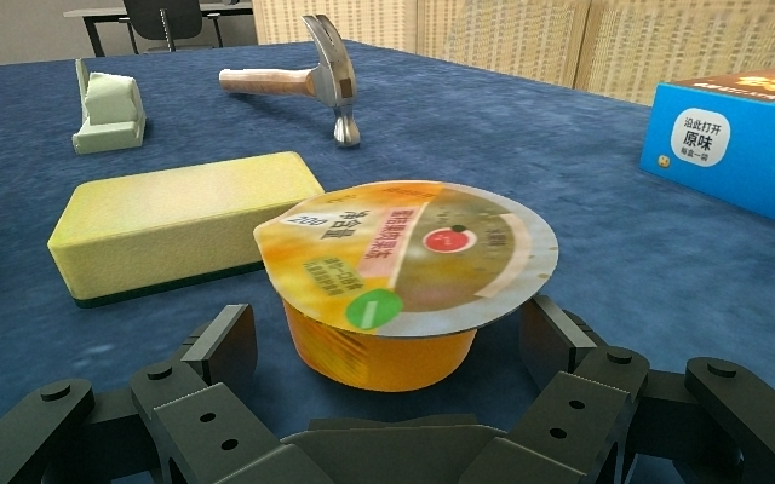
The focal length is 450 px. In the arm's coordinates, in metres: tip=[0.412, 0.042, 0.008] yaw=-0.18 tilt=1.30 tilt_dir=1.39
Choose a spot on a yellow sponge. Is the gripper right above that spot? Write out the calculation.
Yellow sponge: pixel (197, 229)
Spot straight below the gripper: (388, 354)
Gap right in the image ≈ -0.078 m
Gap up in the image ≈ 0.050 m
Image right, in the arm's axes = (cos(yaw), sin(yaw)) = (cos(-0.18), sin(-0.18)) = (0.984, -0.179)
Image up, in the arm's axes = (-sin(yaw), cos(yaw)) = (0.179, 0.984)
Move = gap right · image right + gap up · image up = -0.078 · (0.984, -0.179) + 0.050 · (0.179, 0.984) = (-0.068, 0.063) m
Target = tip + move = (0.412, 0.042) + (-0.068, 0.063) = (0.344, 0.105) m
Length of the move = √((-0.068)² + 0.063²) = 0.093 m
Lined up (within 0.02 m)? 0.093 ≥ 0.02, so no
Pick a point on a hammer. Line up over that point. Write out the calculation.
Hammer: pixel (334, 63)
Spot straight below the gripper: (388, 354)
Gap right in the image ≈ -0.032 m
Gap up in the image ≈ 0.236 m
Image right, in the arm's axes = (cos(yaw), sin(yaw)) = (cos(-0.18), sin(-0.18)) = (0.984, -0.179)
Image up, in the arm's axes = (-sin(yaw), cos(yaw)) = (0.179, 0.984)
Move = gap right · image right + gap up · image up = -0.032 · (0.984, -0.179) + 0.236 · (0.179, 0.984) = (0.011, 0.238) m
Target = tip + move = (0.412, 0.042) + (0.011, 0.238) = (0.423, 0.280) m
Length of the move = √(0.011² + 0.238²) = 0.238 m
Lined up before the move (within 0.02 m)? 0.238 ≥ 0.02, so no
